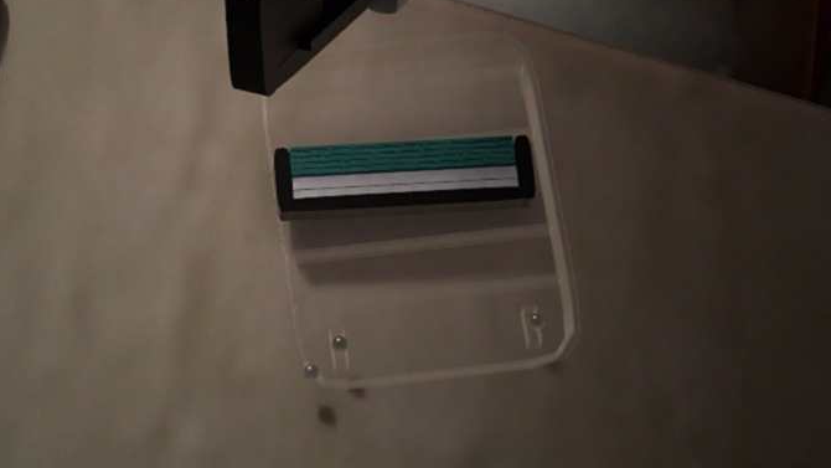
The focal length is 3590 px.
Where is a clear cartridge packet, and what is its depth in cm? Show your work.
Pixel: (454, 260)
Endpoints: (392, 39), (443, 378)
Apparent size = sqrt((443 - 392)^2 + (378 - 39)^2) = 343 px
Actual size: about 5.6 cm
Depth = focal length * actual size / apparent size = 3590 * 5.6 / 343 = 58.6 cm
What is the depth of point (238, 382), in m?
0.549
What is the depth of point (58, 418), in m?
0.544
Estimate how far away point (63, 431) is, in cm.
54.3
